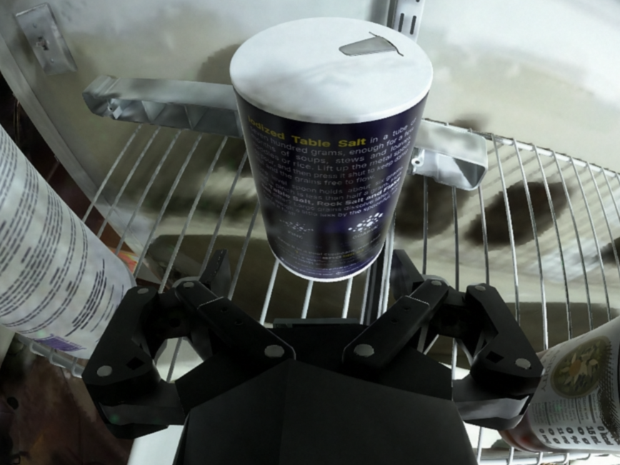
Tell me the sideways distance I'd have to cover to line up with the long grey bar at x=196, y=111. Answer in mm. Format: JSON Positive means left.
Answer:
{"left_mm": 104}
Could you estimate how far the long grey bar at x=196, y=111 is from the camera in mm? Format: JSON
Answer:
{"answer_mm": 301}
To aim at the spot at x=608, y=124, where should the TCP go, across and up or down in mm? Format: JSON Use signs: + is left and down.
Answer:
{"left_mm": -338, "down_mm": -97}
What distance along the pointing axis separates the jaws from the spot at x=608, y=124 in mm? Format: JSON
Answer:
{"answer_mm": 112}
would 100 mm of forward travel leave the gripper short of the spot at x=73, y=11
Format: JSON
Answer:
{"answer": true}
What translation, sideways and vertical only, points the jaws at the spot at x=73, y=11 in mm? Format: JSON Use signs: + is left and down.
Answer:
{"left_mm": 268, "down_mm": -217}
